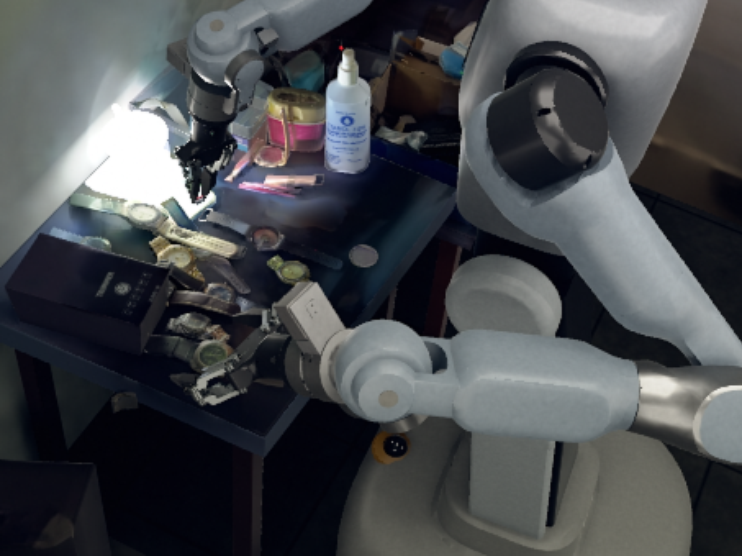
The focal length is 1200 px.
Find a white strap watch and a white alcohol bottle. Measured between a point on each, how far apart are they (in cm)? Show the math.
White strap watch: at (149, 217), depth ≈ 178.9 cm
White alcohol bottle: at (339, 143), depth ≈ 190.8 cm
Offset across the image ≈ 30.0 cm
Depth offset = 190.8 - 178.9 = 11.9 cm
Straight-line distance = √(offset across the image² + depth offset²) = √(30.0² + 11.9²) = 32.3 cm
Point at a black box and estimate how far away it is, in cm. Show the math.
Pixel: (89, 278)
Opposite edges: (14, 272), (162, 314)
Size in pixels = √((162 - 14)² + (314 - 272)²) = 154 px
True size ≈ 20.7 cm
Depth = focal length · true size / size in pixels = 1200 · 20.7 / 154 = 161.3 cm
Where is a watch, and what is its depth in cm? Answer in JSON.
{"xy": [205, 351], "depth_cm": 167.1}
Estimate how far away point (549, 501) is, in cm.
179.1
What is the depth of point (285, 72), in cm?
218.4
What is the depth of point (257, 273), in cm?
179.8
